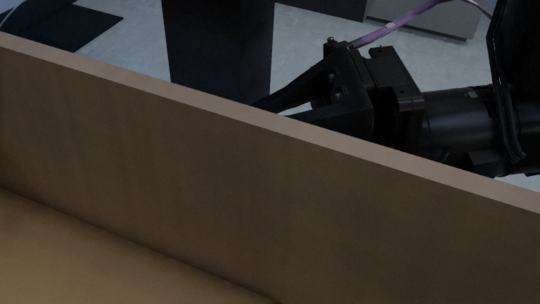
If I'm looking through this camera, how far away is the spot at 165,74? 1.771 m.
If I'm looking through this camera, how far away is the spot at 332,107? 0.242 m.
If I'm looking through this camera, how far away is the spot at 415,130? 0.241 m.
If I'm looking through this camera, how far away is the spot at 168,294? 0.298 m.
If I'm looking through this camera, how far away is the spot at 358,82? 0.247 m.
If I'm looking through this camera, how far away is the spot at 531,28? 0.229 m.
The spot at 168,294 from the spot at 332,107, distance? 0.161 m.
